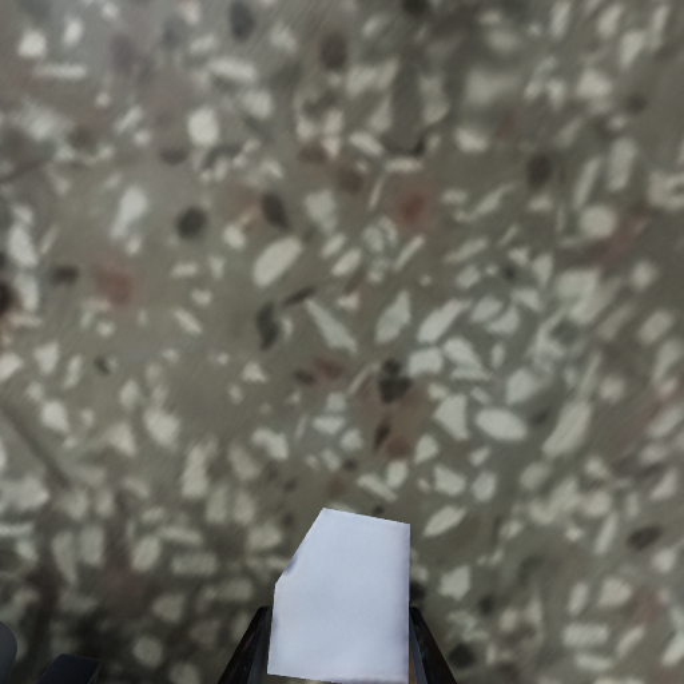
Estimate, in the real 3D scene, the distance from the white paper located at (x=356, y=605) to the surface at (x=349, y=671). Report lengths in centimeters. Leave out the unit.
1.6
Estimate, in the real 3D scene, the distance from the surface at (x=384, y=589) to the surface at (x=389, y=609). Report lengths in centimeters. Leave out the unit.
0.5
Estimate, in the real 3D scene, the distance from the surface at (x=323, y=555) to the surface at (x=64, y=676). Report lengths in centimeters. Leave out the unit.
6.5
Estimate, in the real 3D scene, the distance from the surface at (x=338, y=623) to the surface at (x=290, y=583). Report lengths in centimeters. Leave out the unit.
1.5
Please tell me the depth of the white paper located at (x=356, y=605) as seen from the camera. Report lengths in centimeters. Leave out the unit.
7.9
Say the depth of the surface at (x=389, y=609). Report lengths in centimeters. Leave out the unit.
8.0
